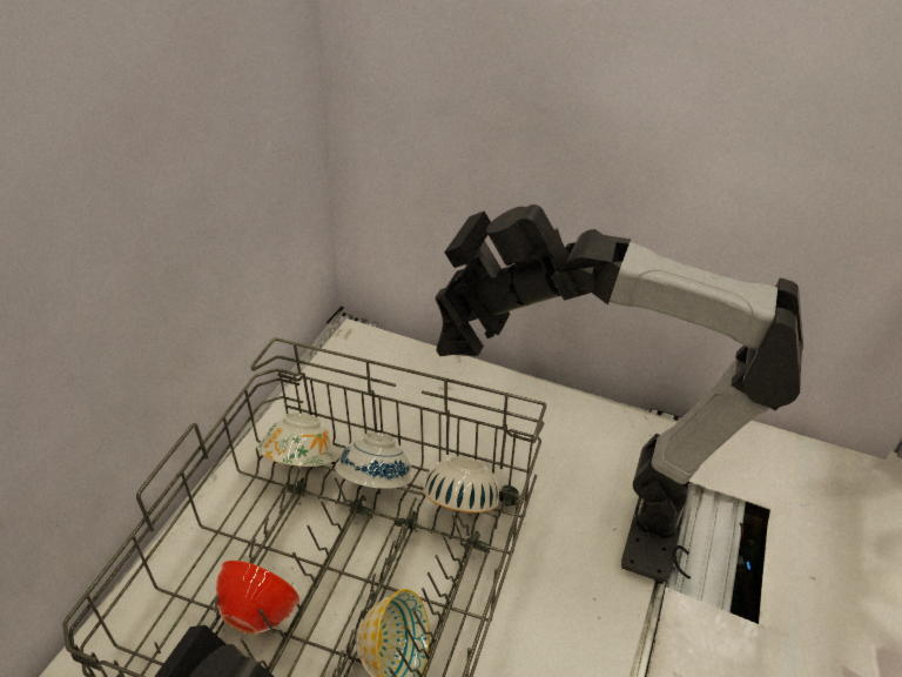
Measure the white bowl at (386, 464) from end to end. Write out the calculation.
Actual span ~ 10.9 cm
Edges: (338, 460), (410, 460)
Span in the image = 410 - 338 = 72 px
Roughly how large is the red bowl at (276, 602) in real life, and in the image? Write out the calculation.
Actual span ~ 10.1 cm
Edges: (216, 581), (287, 617)
Span in the image = sqrt((287 - 216)**2 + (617 - 581)**2) = 80 px
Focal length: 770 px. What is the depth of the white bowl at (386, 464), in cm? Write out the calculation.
Depth = focal length * actual span / span in the image = 770 * 10.9 / 72 = 116.6 cm
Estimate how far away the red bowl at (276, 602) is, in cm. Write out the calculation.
Depth = focal length * actual span / span in the image = 770 * 10.1 / 80 = 97.2 cm
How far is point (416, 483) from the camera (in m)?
1.253
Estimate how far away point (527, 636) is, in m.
1.063
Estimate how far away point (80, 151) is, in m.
0.849
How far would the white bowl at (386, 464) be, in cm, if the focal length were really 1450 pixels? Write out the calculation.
Depth = focal length * actual span / span in the image = 1450 * 10.9 / 72 = 219.5 cm
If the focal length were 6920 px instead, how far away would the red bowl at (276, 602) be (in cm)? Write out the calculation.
Depth = focal length * actual span / span in the image = 6920 * 10.1 / 80 = 873.6 cm
